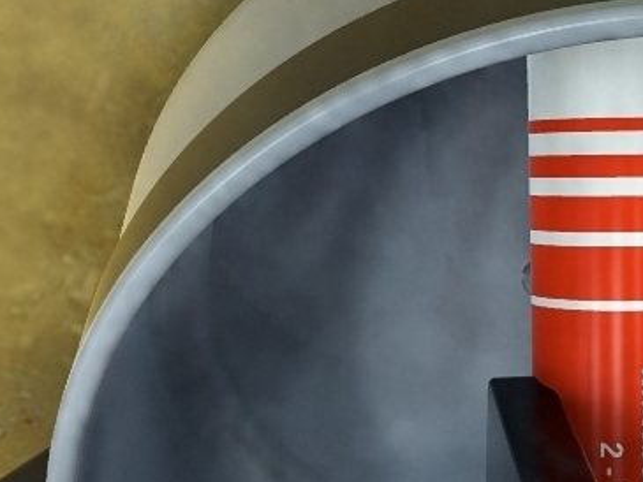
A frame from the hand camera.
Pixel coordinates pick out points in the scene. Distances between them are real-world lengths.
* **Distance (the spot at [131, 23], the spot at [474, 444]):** 8.3 centimetres
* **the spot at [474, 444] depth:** 21.8 centimetres
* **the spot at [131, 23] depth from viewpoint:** 18.7 centimetres
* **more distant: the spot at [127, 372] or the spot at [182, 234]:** the spot at [127, 372]
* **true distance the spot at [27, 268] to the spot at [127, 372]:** 3.2 centimetres
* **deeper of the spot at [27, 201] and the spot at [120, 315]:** the spot at [27, 201]
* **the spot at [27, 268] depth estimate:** 20.6 centimetres
